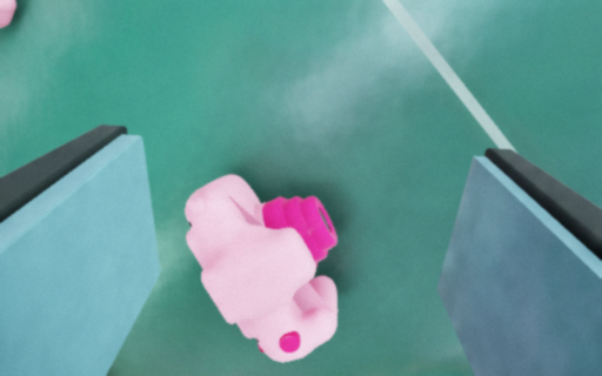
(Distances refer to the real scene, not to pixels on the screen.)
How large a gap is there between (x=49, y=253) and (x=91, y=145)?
0.063 ft

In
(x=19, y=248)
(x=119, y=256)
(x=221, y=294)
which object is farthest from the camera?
(x=221, y=294)

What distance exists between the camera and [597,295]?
0.116 feet

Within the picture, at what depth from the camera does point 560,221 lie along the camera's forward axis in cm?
4.5

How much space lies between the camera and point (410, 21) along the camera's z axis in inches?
5.47

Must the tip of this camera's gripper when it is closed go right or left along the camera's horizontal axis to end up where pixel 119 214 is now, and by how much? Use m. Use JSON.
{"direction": "left", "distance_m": 0.027}

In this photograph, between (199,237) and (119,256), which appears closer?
(119,256)

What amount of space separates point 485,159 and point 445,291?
2.6cm

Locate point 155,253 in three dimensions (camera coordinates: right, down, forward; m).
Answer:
(-0.027, 0.012, 0.071)

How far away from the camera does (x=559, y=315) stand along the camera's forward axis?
1.59 inches

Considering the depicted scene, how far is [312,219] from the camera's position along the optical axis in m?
0.150

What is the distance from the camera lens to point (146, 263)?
67mm

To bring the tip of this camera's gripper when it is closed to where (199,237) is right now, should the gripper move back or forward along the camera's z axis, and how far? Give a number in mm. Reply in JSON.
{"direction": "forward", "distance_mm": 74}

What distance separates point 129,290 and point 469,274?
0.178 feet

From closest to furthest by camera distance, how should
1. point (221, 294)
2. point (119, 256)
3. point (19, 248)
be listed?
point (19, 248), point (119, 256), point (221, 294)

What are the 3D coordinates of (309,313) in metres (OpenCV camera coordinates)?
(0.004, 0.050, 0.153)

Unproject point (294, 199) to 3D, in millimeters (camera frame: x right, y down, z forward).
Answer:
(-3, 5, 157)

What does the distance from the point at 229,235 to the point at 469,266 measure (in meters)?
0.094

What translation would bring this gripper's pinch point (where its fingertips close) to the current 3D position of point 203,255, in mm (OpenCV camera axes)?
(-37, 20, 75)

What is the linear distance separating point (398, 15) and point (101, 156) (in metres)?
0.122

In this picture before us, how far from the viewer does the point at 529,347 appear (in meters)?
0.045

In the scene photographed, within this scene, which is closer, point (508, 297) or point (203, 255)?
point (508, 297)

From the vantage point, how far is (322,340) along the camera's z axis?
15.0 centimetres

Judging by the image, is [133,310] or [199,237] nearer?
[133,310]

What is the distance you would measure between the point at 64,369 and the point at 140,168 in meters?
0.030

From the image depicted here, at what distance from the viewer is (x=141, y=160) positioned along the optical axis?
2.45 inches

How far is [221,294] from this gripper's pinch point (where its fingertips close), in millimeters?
77
